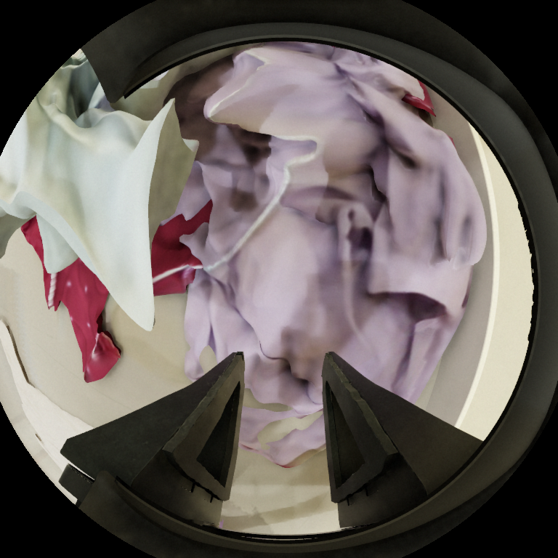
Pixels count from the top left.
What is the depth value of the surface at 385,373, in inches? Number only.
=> 7.0
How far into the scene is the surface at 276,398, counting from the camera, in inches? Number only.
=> 7.2
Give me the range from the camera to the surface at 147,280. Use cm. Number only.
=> 8.0
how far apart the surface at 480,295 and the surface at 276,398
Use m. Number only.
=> 0.230
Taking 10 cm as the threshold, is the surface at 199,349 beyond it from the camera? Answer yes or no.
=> Yes
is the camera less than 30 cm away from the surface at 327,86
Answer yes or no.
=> Yes
